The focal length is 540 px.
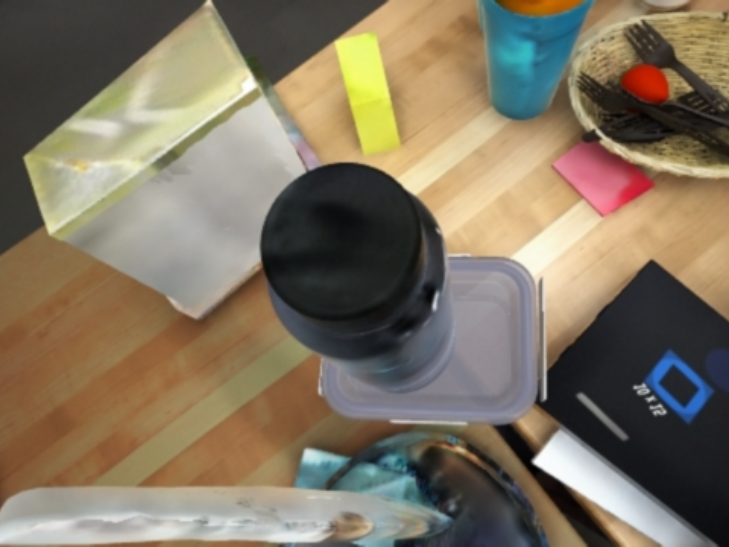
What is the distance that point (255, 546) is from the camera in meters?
0.444

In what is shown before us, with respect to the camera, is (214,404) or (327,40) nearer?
(214,404)

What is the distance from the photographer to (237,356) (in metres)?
0.496

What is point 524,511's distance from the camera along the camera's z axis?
39.8 cm

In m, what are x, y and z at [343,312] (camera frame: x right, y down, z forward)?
(-0.008, 0.015, 0.207)

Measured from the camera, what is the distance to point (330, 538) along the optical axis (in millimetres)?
279

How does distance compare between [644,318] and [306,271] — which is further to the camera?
[644,318]

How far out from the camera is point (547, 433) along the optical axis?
16.92 inches

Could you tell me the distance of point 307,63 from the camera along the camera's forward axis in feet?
1.913

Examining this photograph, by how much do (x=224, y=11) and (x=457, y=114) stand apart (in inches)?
66.15

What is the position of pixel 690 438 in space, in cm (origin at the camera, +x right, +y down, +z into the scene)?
(22.9, 11.6, 36.4)

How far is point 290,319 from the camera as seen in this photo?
23.8cm

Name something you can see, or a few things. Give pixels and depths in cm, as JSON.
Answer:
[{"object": "dark fork", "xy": [611, 98], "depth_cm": 46.1}, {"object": "flat black box", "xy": [621, 385], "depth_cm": 38.2}, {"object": "yellow wedge", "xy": [372, 101], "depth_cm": 50.3}, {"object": "white box", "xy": [148, 195], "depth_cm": 34.3}]

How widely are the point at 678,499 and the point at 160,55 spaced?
0.448 metres

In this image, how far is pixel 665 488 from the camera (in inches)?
14.12

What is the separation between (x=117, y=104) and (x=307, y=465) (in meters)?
0.299

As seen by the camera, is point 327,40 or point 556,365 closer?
point 556,365

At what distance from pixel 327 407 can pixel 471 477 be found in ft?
0.439
